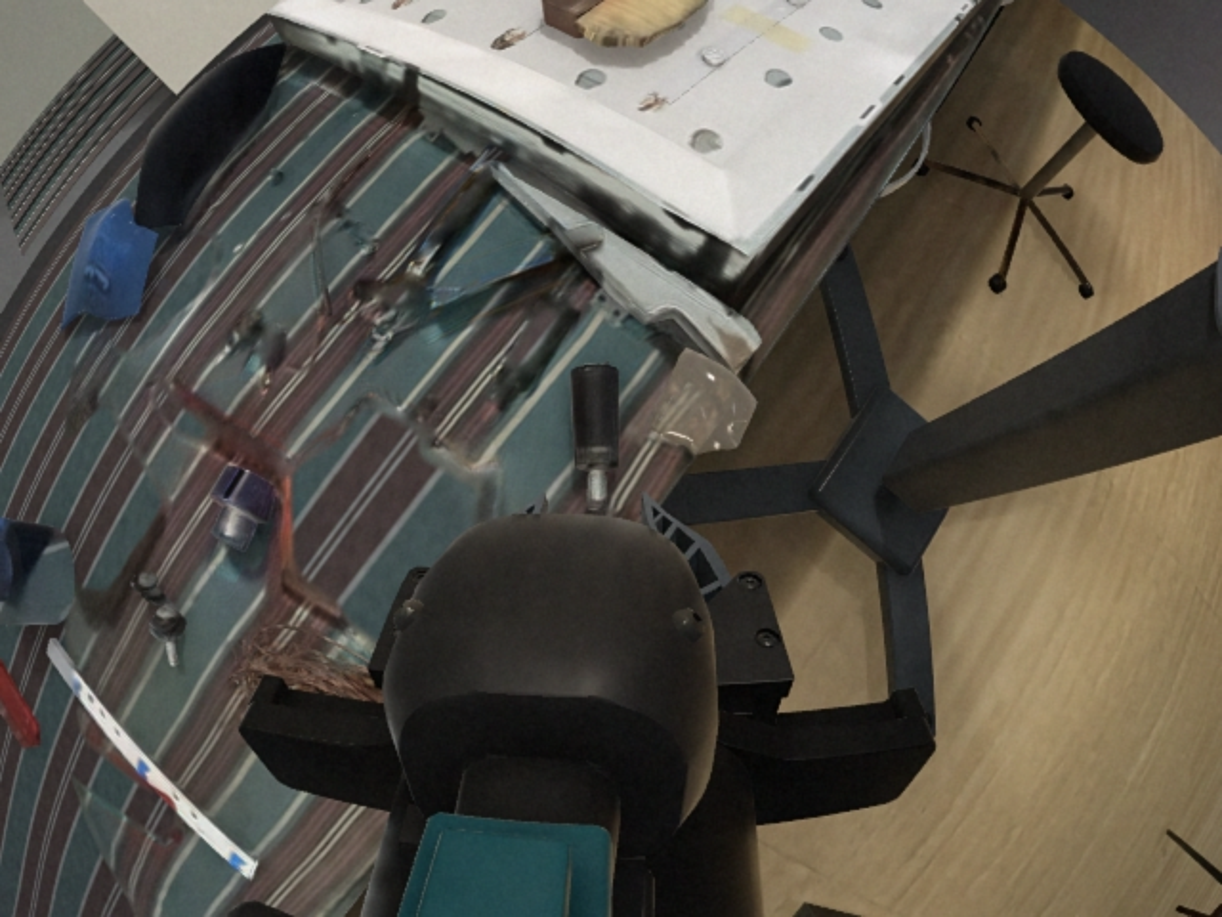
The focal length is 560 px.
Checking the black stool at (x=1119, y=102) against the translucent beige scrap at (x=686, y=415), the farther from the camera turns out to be the black stool.
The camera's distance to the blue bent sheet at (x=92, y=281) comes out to 10 inches.
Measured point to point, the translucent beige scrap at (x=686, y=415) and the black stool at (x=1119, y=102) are 58 inches apart.
